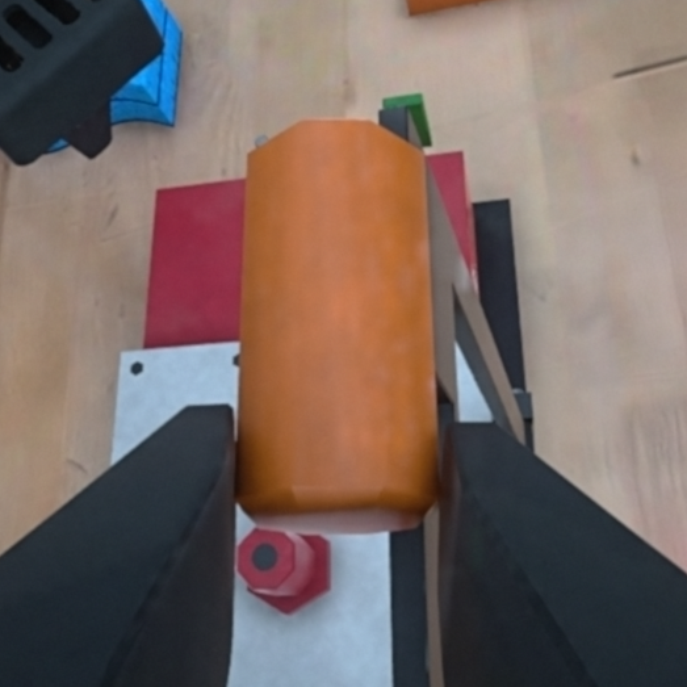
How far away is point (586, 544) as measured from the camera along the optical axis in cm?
4.9

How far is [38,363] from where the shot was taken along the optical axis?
41.6 cm

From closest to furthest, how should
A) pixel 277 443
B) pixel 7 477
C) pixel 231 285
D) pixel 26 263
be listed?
pixel 277 443 < pixel 231 285 < pixel 7 477 < pixel 26 263

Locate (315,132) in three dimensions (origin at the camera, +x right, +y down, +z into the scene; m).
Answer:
(-0.002, -0.018, 0.072)

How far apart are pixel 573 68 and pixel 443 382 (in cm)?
33.6

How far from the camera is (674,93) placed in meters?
0.391

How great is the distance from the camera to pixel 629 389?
35.0 centimetres

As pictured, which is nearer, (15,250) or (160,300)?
(160,300)

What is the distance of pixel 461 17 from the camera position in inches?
16.98

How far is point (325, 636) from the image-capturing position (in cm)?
26.1

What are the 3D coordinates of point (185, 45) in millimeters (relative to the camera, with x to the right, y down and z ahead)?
(-87, -164, 465)

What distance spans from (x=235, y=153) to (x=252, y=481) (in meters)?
0.387

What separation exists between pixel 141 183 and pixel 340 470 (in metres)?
0.403

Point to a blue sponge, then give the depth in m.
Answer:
[155, 113], 0.439 m

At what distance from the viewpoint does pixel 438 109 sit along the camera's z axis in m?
0.416

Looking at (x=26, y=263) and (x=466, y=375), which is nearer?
(x=466, y=375)

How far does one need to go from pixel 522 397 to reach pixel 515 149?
0.175 metres

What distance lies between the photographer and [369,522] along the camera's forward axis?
0.222 ft
